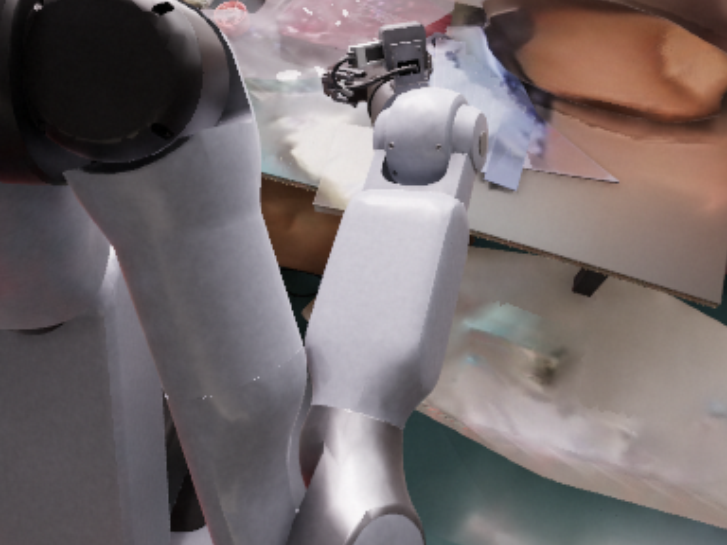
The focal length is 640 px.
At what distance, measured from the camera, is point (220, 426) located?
38.4cm

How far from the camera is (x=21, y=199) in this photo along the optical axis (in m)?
0.41

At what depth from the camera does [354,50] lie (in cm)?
55.9

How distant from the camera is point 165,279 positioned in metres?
0.36

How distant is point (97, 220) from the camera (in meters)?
0.37

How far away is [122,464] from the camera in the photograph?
764 mm

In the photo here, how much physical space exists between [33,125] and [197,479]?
223 millimetres

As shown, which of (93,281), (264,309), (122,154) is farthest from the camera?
(93,281)

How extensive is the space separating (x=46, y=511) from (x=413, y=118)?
0.62 meters

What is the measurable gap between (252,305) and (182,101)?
122mm

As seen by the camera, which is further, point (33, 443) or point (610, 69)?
point (610, 69)

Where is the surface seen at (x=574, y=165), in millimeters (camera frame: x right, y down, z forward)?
(309, -158, 904)

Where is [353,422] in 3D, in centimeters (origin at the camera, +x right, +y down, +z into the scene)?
(-0.6, 9.9, 45.2)

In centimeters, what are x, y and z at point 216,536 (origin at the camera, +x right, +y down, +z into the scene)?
(-8.6, 15.5, 41.2)

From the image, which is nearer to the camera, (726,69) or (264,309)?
(264,309)

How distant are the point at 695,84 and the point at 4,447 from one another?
39.09 inches

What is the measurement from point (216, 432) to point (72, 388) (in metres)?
0.40

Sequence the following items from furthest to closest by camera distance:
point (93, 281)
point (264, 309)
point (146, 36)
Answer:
point (93, 281)
point (264, 309)
point (146, 36)

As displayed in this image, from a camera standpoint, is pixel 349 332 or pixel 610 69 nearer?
pixel 349 332

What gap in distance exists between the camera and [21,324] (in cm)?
61.0

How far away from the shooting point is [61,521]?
2.595 feet

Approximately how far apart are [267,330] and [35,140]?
6.49 inches

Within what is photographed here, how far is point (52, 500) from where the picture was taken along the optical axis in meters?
0.78
